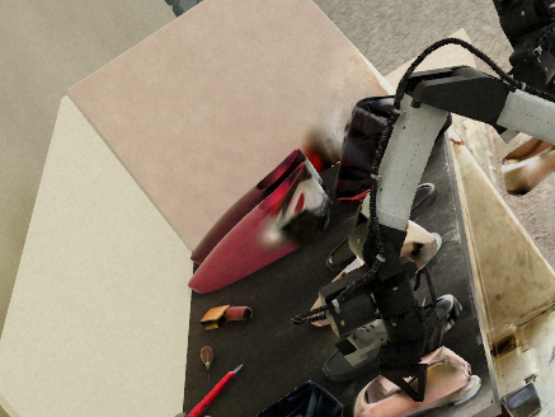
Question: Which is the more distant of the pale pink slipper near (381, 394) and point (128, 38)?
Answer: point (128, 38)

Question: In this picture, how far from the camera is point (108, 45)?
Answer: 4.75 m

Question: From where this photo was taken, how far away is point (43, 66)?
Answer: 4.21 m

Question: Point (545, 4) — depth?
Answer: 3.06 m

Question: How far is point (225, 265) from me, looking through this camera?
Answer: 3.54 m

